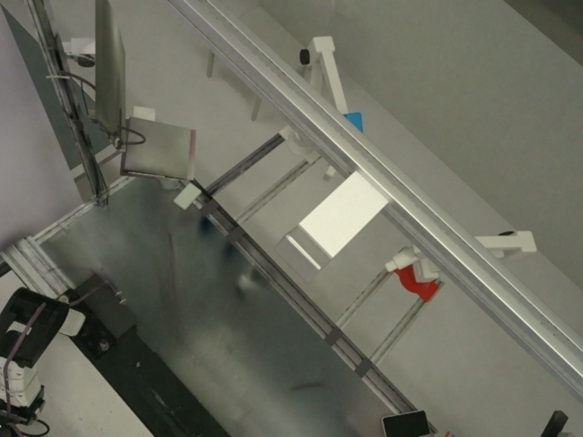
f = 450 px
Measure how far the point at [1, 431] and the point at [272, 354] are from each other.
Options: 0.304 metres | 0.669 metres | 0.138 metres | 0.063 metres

0.669 metres

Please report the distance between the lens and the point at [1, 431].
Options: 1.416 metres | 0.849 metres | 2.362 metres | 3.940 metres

0.849 metres

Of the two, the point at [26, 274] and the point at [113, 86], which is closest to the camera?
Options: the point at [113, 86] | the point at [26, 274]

the point at [113, 86]

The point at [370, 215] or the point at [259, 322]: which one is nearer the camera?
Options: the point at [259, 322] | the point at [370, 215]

the point at [370, 215]

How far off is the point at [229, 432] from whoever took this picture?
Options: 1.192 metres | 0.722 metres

1.192 metres

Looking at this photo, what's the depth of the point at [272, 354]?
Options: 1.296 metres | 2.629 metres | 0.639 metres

1.296 metres

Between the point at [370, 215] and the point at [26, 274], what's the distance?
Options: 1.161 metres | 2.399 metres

1.161 metres

